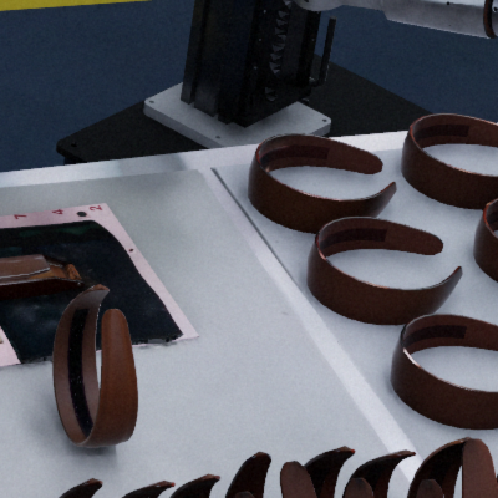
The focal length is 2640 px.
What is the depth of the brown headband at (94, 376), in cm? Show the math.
Real size ≈ 12.9 cm
Edges: (83, 291), (103, 446)
Size in pixels = √((103 − 83)² + (446 − 291)²) = 156 px
Depth = focal length × real size / size in pixels = 2640 × 12.9 / 156 = 218.3 cm
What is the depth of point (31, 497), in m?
2.159
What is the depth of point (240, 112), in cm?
334.2
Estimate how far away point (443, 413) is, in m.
2.321
